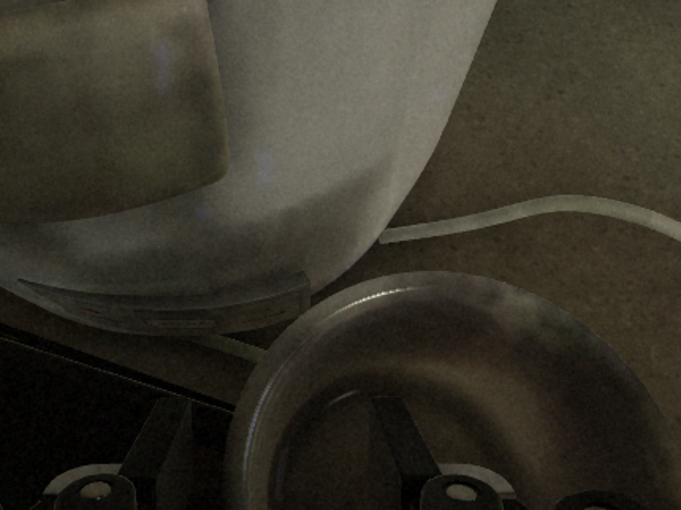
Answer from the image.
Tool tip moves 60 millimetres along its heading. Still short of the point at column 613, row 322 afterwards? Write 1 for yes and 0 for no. 1
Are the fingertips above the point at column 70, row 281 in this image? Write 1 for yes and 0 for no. 0
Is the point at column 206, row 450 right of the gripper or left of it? left
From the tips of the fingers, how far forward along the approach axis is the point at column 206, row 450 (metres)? around 0.078 metres
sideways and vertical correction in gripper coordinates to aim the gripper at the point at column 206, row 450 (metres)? left 0.028 metres; down 0.044 metres
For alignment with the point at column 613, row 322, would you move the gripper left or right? right
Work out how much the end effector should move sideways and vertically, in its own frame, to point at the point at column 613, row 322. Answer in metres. right 0.156 metres; down 0.010 metres
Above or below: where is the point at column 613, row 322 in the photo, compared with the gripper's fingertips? above
